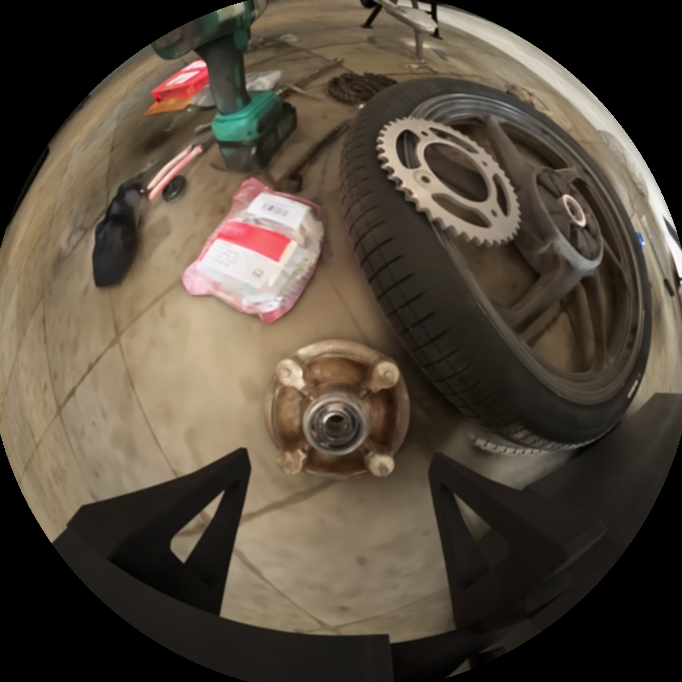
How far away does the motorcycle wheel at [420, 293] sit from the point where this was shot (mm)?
163 mm
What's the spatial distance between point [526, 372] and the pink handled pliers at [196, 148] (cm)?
49.9 cm
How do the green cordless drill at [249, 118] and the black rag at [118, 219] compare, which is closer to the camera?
the green cordless drill
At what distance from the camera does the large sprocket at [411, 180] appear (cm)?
16.1 cm
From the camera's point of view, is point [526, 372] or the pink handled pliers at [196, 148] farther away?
the pink handled pliers at [196, 148]
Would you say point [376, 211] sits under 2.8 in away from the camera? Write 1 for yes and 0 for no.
0
